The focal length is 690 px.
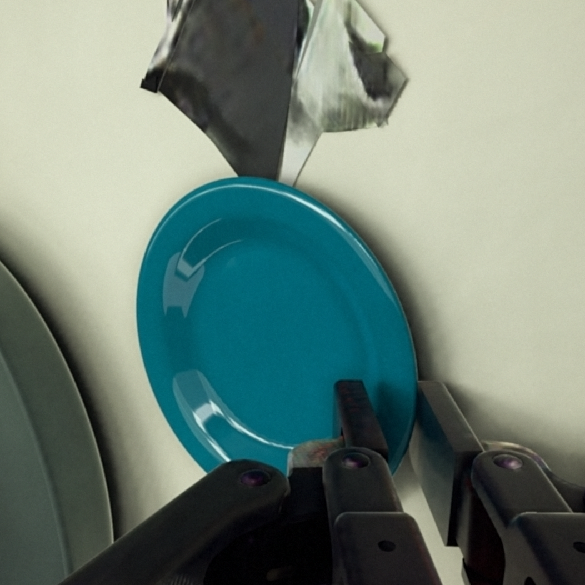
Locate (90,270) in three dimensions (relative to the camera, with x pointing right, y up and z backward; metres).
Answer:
(-0.074, 0.008, -0.249)

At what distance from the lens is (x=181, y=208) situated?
0.196 meters

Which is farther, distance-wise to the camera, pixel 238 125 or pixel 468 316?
pixel 238 125

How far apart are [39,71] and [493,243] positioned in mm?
174

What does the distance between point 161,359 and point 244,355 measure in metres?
0.031

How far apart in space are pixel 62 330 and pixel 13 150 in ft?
0.236

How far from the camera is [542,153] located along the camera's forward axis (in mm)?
143

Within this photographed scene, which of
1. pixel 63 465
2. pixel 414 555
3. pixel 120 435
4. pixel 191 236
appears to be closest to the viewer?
pixel 414 555

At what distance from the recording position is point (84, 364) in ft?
0.868

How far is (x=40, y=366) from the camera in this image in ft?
0.792

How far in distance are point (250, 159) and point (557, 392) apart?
98mm

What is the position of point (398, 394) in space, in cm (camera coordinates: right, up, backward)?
(2.5, -2.4, -16.4)

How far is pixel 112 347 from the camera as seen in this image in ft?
0.823

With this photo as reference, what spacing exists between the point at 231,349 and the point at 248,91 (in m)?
0.075

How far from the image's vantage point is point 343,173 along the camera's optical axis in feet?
0.571

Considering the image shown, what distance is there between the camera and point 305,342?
0.620 feet

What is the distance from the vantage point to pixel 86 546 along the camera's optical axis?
0.789 ft

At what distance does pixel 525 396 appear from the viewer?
0.515 feet

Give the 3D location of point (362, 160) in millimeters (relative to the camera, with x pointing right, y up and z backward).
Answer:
(17, 32, -170)

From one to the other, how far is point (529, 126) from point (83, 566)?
4.62 inches

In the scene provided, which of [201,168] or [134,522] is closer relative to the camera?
[201,168]

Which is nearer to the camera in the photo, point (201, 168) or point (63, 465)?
point (201, 168)

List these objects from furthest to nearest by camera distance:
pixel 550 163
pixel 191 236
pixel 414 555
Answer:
1. pixel 191 236
2. pixel 550 163
3. pixel 414 555
